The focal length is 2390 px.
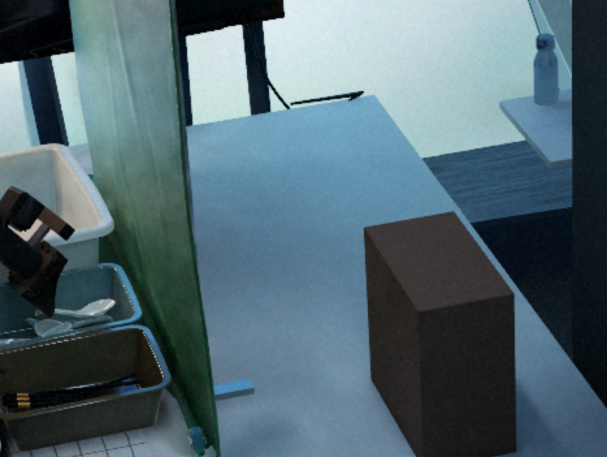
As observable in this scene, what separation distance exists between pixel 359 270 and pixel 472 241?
1.916 feet

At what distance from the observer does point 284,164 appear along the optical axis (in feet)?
16.12

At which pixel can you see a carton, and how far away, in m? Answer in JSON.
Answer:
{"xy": [462, 410], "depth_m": 3.861}

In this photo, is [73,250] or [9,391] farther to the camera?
[73,250]

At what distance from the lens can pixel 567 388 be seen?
161.16 inches

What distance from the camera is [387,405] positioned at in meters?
4.06

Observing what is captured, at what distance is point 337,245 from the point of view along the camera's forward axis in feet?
15.06

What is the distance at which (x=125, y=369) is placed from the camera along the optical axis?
13.744 ft

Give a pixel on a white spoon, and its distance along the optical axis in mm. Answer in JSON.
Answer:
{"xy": [99, 310], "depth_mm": 4317}

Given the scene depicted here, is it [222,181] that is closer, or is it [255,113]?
[222,181]

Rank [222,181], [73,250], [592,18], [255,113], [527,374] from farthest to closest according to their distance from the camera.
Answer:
[255,113]
[222,181]
[73,250]
[527,374]
[592,18]

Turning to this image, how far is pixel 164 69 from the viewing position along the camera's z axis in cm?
377.4

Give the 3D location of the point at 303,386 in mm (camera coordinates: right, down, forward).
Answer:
(0, 273, 4147)

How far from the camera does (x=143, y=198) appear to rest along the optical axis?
423.3cm

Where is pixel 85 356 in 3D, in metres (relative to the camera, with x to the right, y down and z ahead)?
(-0.381, 0.222, 4.164)

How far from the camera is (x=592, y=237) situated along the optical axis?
4.05m

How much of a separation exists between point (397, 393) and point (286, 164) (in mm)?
1033

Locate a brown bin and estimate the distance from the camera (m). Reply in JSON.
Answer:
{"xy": [131, 345], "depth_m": 4.179}

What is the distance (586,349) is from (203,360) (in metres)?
0.71

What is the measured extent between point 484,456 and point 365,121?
1.31 metres
